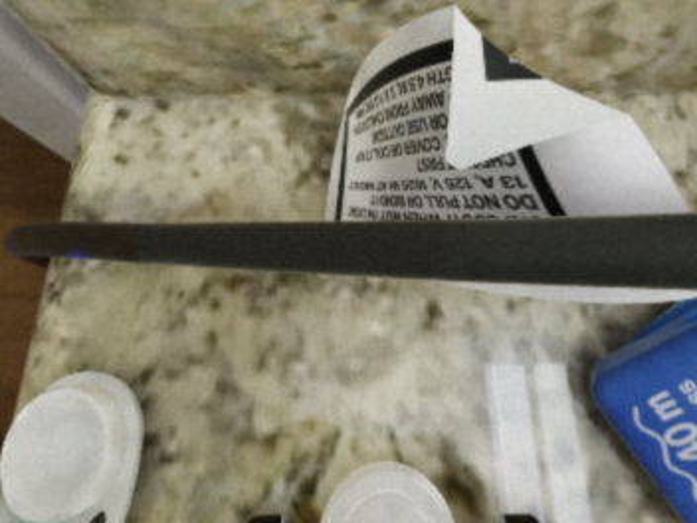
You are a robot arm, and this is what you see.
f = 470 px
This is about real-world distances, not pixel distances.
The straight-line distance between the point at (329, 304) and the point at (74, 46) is 9.8 cm.
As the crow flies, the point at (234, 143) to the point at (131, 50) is 4.0 cm.
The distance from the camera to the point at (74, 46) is 11.3 cm.
